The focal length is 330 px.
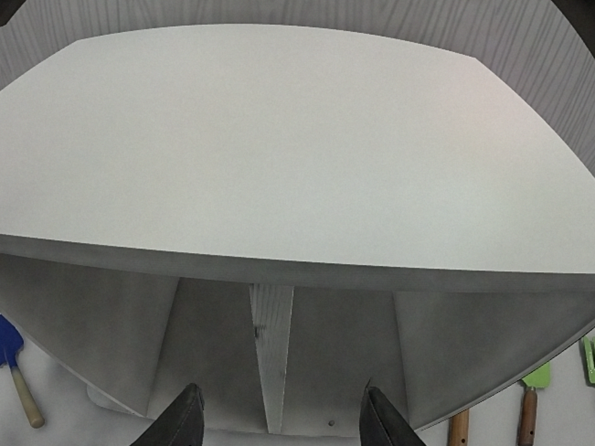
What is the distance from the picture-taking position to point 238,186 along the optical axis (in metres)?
0.096

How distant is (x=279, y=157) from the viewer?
0.352ft

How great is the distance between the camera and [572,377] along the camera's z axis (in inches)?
13.50

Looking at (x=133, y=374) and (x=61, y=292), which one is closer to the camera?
(x=61, y=292)

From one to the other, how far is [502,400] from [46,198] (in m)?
0.496

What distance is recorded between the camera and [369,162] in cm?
10.9

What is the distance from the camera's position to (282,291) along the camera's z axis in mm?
91

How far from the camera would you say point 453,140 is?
12.8 cm

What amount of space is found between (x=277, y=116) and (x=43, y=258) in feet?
0.332

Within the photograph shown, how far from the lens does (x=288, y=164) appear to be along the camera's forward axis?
10.5 centimetres

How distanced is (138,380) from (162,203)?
0.292m

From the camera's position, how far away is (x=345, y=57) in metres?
0.195

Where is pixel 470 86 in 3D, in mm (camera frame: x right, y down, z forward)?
(115, -94, 188)

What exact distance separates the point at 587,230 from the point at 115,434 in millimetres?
449

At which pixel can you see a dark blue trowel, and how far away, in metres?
[5, 336], 0.330 metres

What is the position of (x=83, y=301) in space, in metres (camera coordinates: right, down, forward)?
(-0.159, 0.056, 0.204)

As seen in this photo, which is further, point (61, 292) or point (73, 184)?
point (61, 292)
